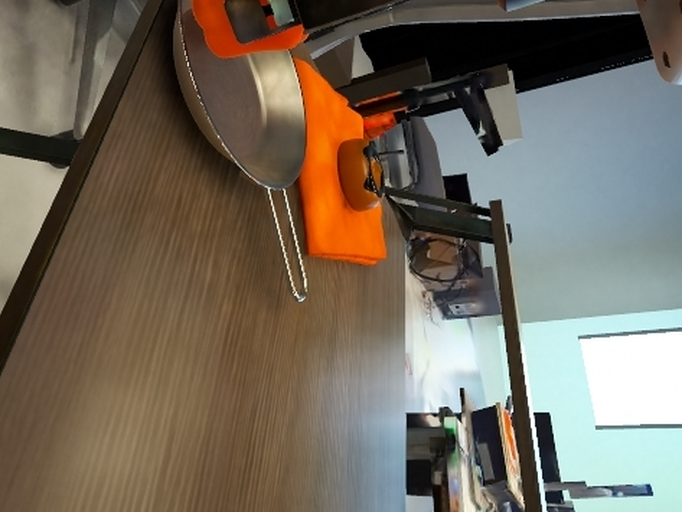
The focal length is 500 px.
The depth offset of the orange brown round toy seen at x=362, y=178 relative to the surface at x=149, y=237 is eighteen centimetres.
Of the two, the surface at x=198, y=95 and the silver frying pan seen at x=267, y=103, the farther is the silver frying pan seen at x=267, y=103.
The depth of the surface at x=346, y=325 is forty-four centimetres.
The real-world distance between the silver frying pan seen at x=267, y=103 and the orange brown round toy seen at x=362, y=178 is approximately ten centimetres.
Of the surface at x=267, y=456 and the surface at x=459, y=6, the one in front from the camera's view is the surface at x=267, y=456.
Seen from the camera, the surface at x=103, y=382 lies at a depth of nineteen centimetres.
From the lens, the surface at x=201, y=284 is about twenty-six centimetres away.
